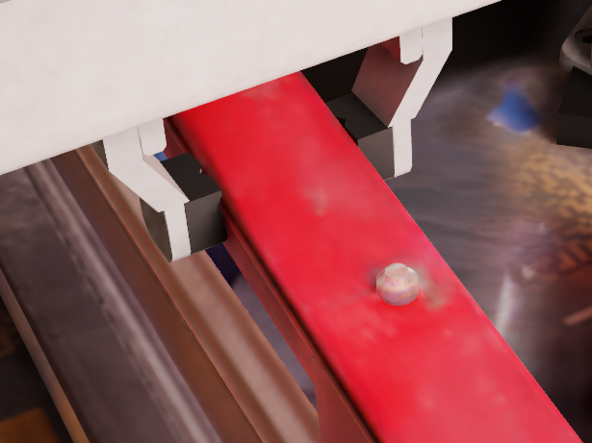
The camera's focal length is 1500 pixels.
The depth of the spot at pixel (14, 235) is 70.9 cm.
The z-distance from the camera to the spot at pixel (166, 254) is 35.0 cm.
From the camera, the spot at pixel (172, 265) is more distant than the spot at pixel (370, 125) by 15.0 cm.
Relative to the camera, the spot at pixel (137, 177) sits at a depth of 32.7 cm.
From the spot at pixel (237, 42) to the spot at pixel (370, 125) it is 5.8 cm.
The spot at pixel (477, 17) is more remote from the camera than the spot at pixel (237, 42) by 58.8 cm.
